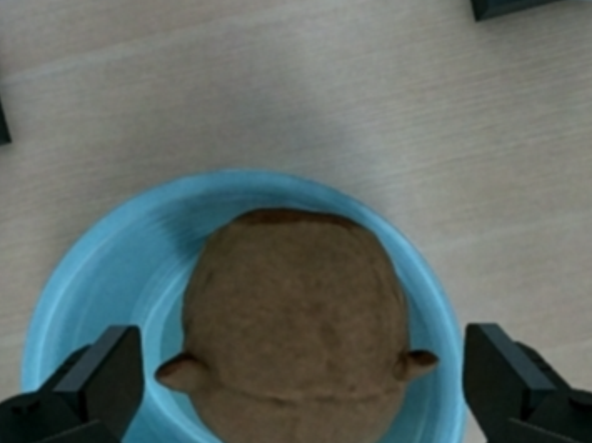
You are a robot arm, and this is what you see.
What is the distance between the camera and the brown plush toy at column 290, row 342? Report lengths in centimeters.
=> 19.0 centimeters
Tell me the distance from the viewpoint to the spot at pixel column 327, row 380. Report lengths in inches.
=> 7.6 inches
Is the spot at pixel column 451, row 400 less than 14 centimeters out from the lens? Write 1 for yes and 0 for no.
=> 0
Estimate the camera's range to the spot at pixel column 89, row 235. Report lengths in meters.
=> 0.295 meters
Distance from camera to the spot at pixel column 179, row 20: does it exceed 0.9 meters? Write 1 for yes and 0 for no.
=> 0
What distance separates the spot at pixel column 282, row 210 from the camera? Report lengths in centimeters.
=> 23.8 centimeters
